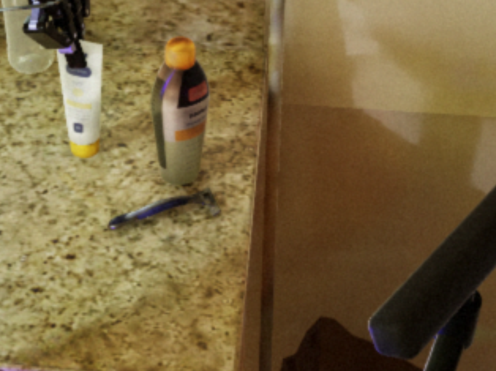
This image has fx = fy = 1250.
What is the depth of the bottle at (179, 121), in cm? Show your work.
Real span ~ 6.4 cm
Opposite edges: (151, 120), (206, 123)
Apparent span = sqrt((206 - 151)**2 + (123 - 120)**2) = 55 px
Distance = focal length * real span / apparent span = 1250 * 6.4 / 55 = 145.5 cm
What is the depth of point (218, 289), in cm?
132.3
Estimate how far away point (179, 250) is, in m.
1.369
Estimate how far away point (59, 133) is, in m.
1.526
